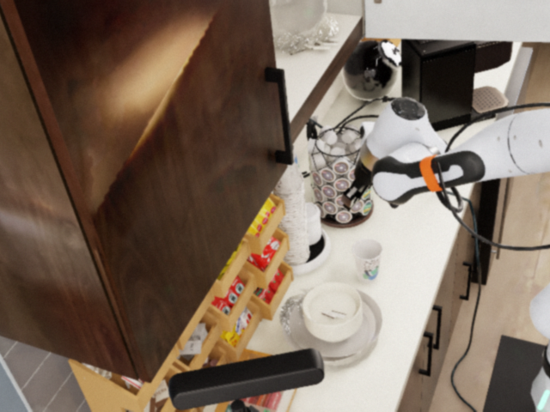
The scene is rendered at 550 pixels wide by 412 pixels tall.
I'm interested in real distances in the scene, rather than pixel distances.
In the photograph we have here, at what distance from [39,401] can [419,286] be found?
3.502ft

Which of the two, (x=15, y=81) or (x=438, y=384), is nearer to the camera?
(x=15, y=81)

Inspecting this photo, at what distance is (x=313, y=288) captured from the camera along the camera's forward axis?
6.149 ft

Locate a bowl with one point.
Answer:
(328,297)

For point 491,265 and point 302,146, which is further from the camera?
point 491,265

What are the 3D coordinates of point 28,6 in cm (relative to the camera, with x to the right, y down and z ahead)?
(-25.4, -20.6, 74.7)

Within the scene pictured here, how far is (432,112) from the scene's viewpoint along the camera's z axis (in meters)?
2.509

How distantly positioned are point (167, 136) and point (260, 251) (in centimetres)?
80.9

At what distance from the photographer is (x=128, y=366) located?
114.0 centimetres

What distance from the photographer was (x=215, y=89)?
1164mm

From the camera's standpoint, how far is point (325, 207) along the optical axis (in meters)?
2.215

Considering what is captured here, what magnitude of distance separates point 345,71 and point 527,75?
2.716 feet

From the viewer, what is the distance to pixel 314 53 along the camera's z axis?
177.3 centimetres

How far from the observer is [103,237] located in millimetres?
952

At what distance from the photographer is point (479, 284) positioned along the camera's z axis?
2440 millimetres

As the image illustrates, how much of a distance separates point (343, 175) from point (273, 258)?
354mm

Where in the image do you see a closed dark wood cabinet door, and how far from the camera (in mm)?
(155,172), 1042 mm

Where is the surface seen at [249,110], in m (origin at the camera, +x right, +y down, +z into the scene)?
(-0.045, -0.171, 1.302)

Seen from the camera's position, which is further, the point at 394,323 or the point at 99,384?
the point at 394,323
